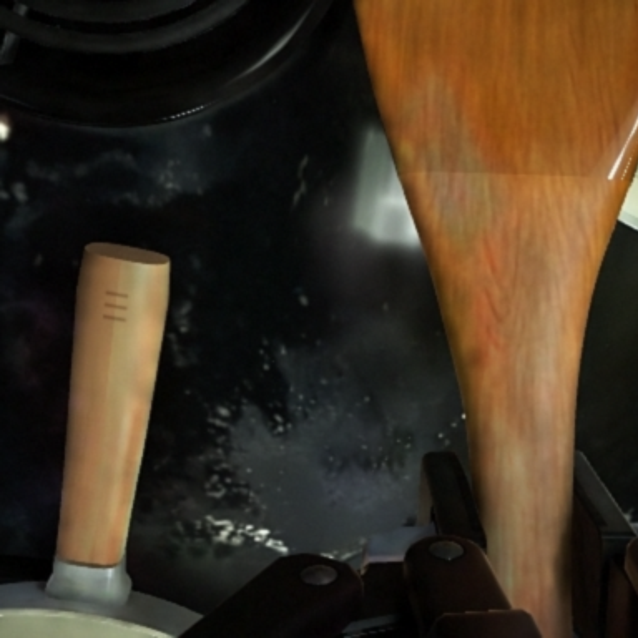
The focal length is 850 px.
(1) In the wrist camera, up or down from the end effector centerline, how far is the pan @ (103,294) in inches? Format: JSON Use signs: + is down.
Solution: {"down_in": -0.2}
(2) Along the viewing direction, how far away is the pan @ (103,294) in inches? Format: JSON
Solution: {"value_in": 13.1}
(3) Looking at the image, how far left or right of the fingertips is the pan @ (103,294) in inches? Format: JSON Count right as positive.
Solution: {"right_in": -4.9}
